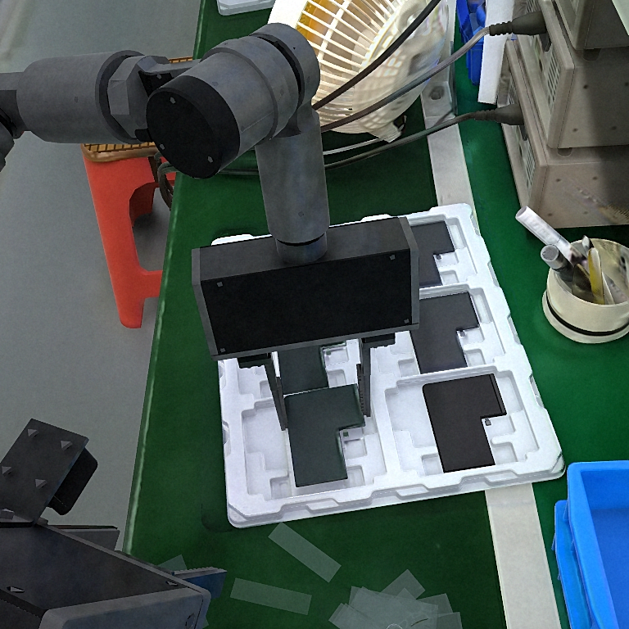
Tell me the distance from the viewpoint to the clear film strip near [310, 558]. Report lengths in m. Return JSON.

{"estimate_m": 0.616}

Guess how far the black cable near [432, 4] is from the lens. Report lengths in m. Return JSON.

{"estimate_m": 0.700}

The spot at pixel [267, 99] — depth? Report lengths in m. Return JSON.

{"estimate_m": 0.425}

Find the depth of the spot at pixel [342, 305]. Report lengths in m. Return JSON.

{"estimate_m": 0.568}

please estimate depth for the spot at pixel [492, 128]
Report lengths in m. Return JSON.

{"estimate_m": 0.929}

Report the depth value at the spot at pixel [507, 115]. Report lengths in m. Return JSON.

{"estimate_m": 0.799}

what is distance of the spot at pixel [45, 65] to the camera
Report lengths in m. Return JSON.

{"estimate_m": 0.529}

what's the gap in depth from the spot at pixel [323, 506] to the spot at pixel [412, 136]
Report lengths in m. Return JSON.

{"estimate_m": 0.198}

